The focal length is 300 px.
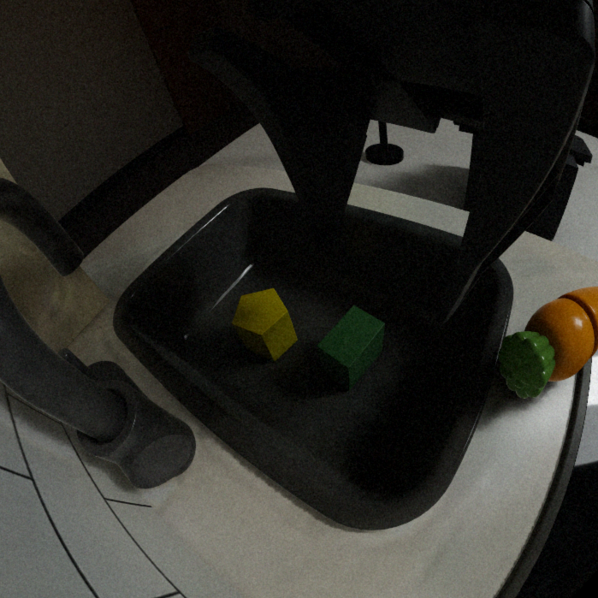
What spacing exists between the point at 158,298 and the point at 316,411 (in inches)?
5.90

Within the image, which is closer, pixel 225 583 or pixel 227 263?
pixel 225 583

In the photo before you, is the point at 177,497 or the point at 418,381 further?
the point at 418,381

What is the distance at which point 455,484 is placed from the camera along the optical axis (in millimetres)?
103

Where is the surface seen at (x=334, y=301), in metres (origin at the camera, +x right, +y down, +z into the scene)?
(0.030, 0.002, 0.253)

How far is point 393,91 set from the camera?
9.4 cm

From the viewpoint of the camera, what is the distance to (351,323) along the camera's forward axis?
0.630 ft

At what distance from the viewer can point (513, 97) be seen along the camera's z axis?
38 millimetres

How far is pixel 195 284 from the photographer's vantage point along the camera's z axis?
0.251 metres

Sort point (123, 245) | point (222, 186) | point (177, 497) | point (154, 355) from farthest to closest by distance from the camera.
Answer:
point (222, 186), point (123, 245), point (154, 355), point (177, 497)

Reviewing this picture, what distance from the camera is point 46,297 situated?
0.164 meters

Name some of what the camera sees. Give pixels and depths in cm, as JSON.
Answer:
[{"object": "yellow block", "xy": [250, 322], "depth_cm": 20.5}, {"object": "green block", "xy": [335, 349], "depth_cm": 18.3}, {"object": "orange carrot", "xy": [569, 346], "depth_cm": 9.4}]

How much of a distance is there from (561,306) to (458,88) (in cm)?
10.4

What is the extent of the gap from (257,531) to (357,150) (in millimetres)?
189

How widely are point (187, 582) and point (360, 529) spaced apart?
7.1 centimetres

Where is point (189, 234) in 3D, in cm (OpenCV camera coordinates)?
(-9.1, -5.4, 23.7)

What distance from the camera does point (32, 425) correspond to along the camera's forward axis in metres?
0.083

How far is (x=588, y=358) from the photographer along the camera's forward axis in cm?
9.4
